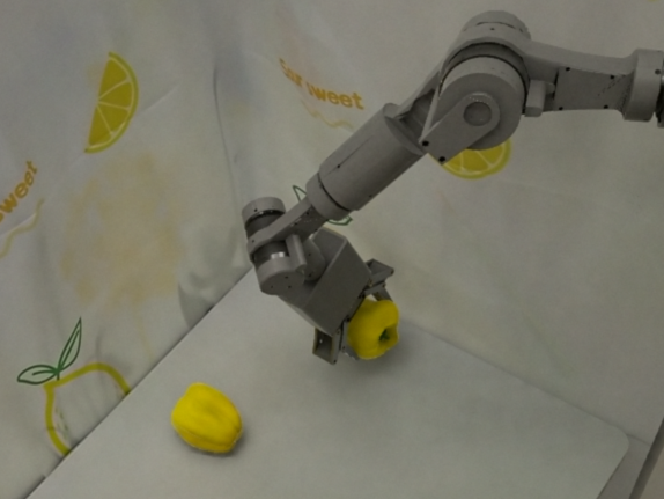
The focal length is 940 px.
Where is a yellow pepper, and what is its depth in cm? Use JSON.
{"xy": [201, 404], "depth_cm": 119.2}
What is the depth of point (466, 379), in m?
1.249
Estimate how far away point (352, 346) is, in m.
1.226
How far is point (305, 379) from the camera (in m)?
1.282
